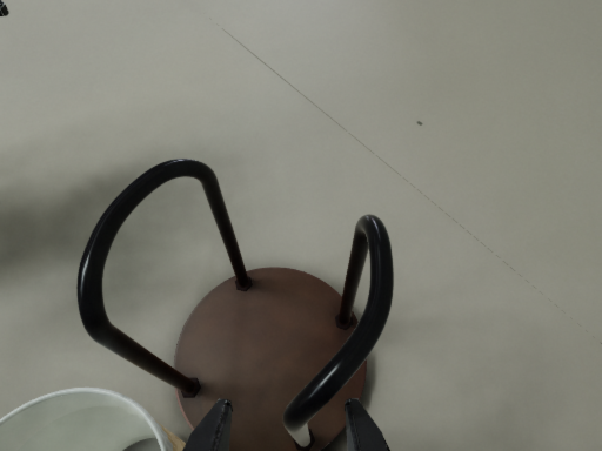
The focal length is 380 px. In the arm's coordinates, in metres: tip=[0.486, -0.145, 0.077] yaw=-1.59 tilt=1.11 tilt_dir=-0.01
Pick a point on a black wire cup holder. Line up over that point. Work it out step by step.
Black wire cup holder: at (279, 384)
Going straight down, the gripper lands at: (294, 431)
Offset right in the picture ≈ -0.008 m
Offset up in the picture ≈ 0.022 m
Picture right, in the arm's axes = (cos(yaw), sin(yaw)) = (cos(-1.59), sin(-1.59)) = (-0.019, -1.000)
Picture up, in the arm's axes = (-sin(yaw), cos(yaw)) = (1.000, -0.019)
Move = offset right · picture right + offset up · picture up = -0.008 · (-0.019, -1.000) + 0.022 · (1.000, -0.019) = (0.022, 0.008) m
Goal = tip + move = (0.486, -0.145) + (0.022, 0.008) = (0.508, -0.137) m
Distance to move = √(0.022² + 0.008²) = 0.023 m
Lined up already (within 0.02 m)? 0.023 ≥ 0.02, so no
